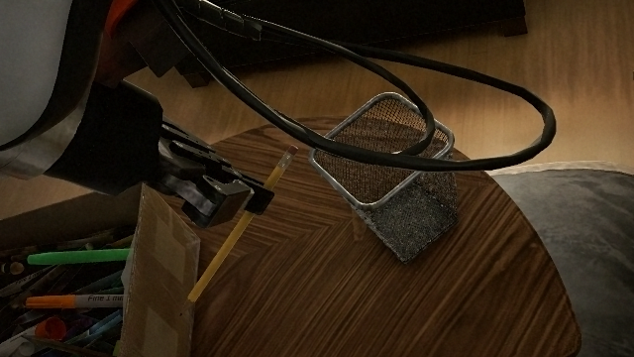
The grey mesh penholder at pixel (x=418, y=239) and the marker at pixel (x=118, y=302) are 28.6 centimeters apart.
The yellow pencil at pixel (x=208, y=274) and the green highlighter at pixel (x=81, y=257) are 18.4 centimeters apart.
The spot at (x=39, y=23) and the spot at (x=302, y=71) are 215.3 centimeters apart.
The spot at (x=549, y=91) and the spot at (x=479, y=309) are 147.2 centimeters apart.
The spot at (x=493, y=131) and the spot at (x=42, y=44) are 176.0 centimeters apart.
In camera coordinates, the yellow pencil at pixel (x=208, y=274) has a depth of 54.8 centimeters.
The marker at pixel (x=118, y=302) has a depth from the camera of 64.5 centimeters.
